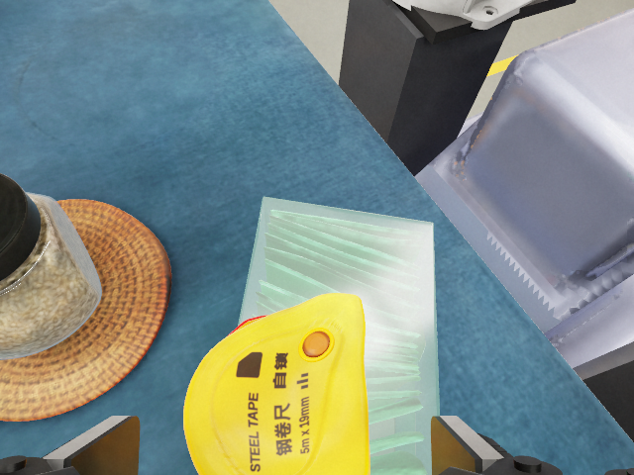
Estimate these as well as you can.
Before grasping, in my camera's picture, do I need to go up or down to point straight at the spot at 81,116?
Up
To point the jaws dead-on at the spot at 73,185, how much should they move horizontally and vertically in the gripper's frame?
Left: 0.182 meters; up: 0.129 meters
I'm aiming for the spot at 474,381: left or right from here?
Right
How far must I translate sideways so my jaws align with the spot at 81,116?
Left: 0.195 meters
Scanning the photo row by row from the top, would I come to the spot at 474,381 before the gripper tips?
Yes
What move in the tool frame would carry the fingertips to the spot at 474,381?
Right: 0.113 meters; down: 0.013 meters; forward: 0.162 meters
